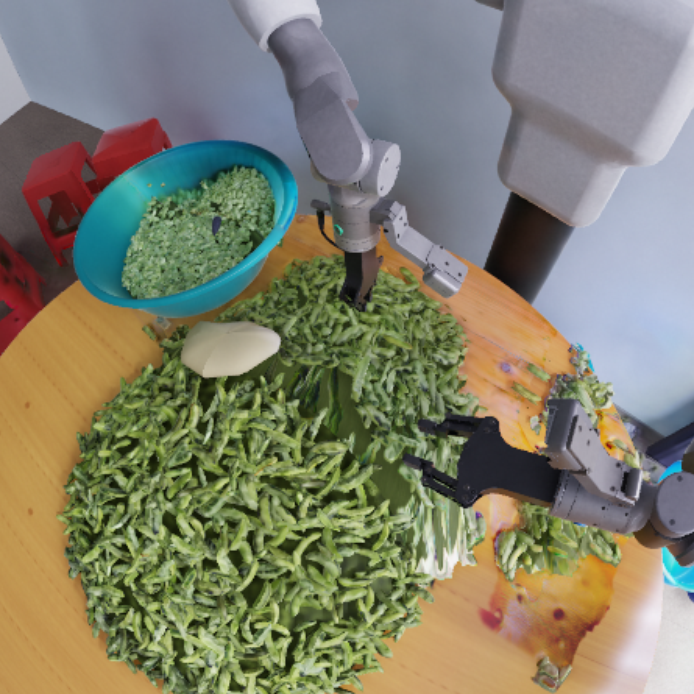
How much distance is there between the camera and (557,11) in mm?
339

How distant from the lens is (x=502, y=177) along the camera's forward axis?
1.981ft

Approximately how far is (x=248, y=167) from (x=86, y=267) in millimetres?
357

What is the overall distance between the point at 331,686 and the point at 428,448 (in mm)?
352

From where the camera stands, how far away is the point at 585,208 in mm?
536

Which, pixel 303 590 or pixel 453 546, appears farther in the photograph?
pixel 453 546

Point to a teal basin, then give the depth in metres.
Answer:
(141,261), 0.762 metres

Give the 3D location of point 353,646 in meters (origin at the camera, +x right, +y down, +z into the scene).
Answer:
(0.003, 0.398, 0.486)

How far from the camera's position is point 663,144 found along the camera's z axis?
1.233 feet

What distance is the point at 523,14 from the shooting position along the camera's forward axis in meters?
0.369

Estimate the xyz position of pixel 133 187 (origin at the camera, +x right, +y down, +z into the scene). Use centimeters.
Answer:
(-43.7, -32.1, 77.4)

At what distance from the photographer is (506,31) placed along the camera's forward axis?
0.407 metres

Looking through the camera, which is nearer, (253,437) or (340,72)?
(340,72)

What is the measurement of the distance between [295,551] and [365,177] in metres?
0.429

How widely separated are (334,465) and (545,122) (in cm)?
53.0

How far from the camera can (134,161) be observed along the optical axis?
59.79 inches

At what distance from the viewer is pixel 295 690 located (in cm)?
44.0
